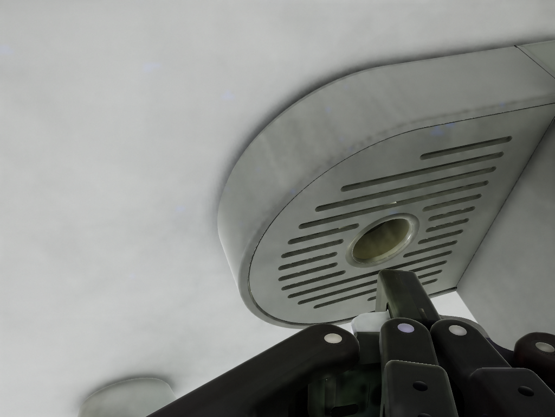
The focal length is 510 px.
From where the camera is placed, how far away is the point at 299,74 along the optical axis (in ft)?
0.49

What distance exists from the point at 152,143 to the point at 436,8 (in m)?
0.09

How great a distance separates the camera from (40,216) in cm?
15.4

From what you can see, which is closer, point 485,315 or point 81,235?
point 81,235

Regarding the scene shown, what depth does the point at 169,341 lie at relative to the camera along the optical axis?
234 mm

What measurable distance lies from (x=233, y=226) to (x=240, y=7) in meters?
0.06

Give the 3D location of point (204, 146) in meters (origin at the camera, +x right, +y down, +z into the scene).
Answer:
(-0.022, -0.019, 0.157)

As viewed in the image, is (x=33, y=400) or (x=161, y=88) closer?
(x=161, y=88)

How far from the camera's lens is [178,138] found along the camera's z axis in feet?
0.49

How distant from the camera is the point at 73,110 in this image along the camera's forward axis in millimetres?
132

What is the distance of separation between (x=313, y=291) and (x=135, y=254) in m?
0.07

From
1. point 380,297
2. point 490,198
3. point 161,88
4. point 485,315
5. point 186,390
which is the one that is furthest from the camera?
point 186,390

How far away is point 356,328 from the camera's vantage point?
134 millimetres

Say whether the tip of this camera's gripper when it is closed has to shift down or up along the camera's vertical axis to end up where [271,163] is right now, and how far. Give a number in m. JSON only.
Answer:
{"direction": "up", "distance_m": 0.042}

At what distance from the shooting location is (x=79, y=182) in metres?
0.15

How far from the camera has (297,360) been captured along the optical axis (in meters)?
0.11

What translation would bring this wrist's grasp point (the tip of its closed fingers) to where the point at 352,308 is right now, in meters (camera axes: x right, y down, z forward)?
(-0.008, 0.012, 0.038)

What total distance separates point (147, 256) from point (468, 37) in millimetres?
132

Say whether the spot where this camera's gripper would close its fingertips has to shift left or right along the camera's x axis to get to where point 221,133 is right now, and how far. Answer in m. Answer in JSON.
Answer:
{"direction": "left", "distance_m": 0.056}

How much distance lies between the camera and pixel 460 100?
0.14 metres

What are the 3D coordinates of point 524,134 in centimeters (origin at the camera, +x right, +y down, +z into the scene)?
(7.7, -2.3, 16.0)

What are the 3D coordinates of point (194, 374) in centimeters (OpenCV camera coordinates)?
(-4.4, 8.7, 26.7)

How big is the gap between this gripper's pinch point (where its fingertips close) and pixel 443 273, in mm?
54

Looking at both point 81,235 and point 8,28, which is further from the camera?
point 81,235

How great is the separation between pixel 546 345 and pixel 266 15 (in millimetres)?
105

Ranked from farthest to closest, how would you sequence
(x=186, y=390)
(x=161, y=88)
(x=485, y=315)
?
(x=186, y=390)
(x=485, y=315)
(x=161, y=88)

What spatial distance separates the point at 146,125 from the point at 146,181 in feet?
0.07
